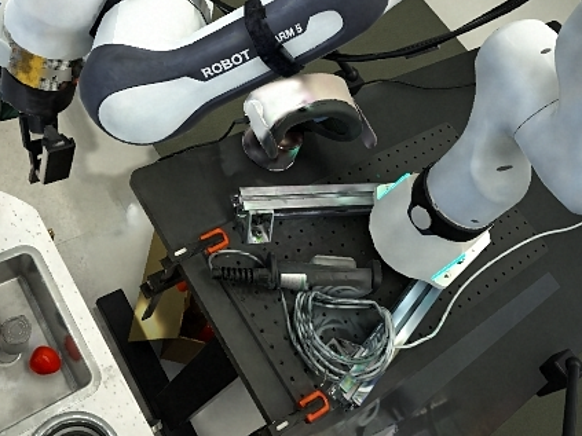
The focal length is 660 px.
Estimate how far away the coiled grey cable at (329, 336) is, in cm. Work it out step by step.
True size ≈ 14.6 cm
Edge pixels: (291, 330), (394, 347)
Size in pixels = sqrt((394 - 291)^2 + (347 - 330)^2) = 104 px
Distance from the camera = focal length * true size / size in pixels = 660 * 14.6 / 104 = 92.7 cm
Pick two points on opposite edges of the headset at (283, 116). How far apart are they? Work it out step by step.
True size ≈ 20.3 cm
Edge pixels: (235, 122), (360, 108)
Size in pixels = sqrt((360 - 235)^2 + (122 - 108)^2) = 126 px
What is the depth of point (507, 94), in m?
0.775
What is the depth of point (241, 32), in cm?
47.4
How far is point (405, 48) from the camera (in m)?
0.487
